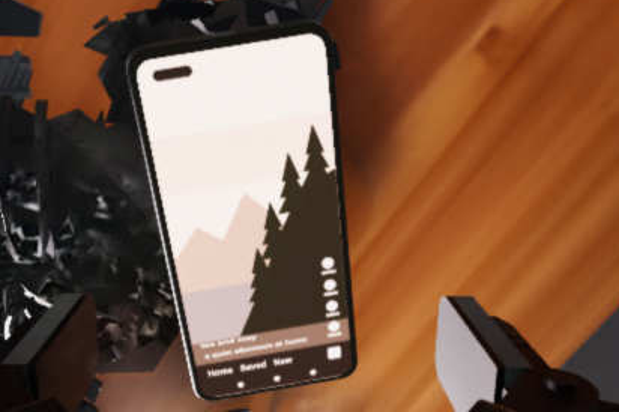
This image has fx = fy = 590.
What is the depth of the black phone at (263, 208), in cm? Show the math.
Actual span ~ 7.8 cm
Edges: (159, 226), (343, 195)
Apparent span = sqrt((343 - 159)**2 + (226 - 195)**2) = 187 px
Distance from the camera = focal length * actual span / apparent span = 590 * 7.8 / 187 = 24.6 cm
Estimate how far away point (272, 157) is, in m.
0.240
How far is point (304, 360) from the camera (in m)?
0.277
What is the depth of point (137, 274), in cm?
28.3
